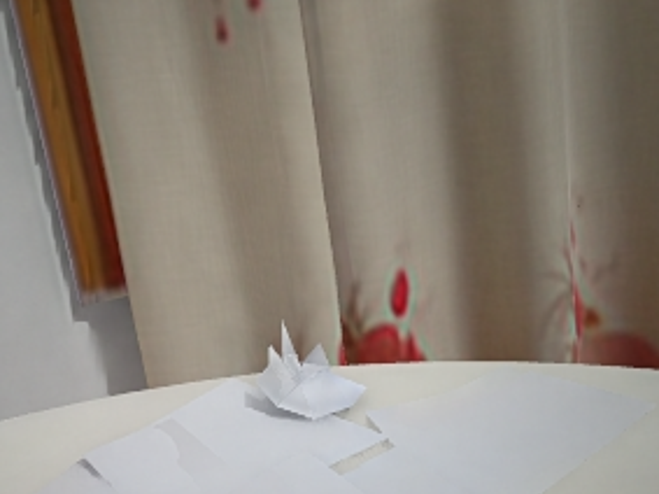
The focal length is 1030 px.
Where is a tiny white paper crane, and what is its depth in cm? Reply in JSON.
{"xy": [313, 392], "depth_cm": 51.6}
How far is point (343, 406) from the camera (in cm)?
51.6
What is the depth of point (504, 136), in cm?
83.4
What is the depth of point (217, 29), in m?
0.751
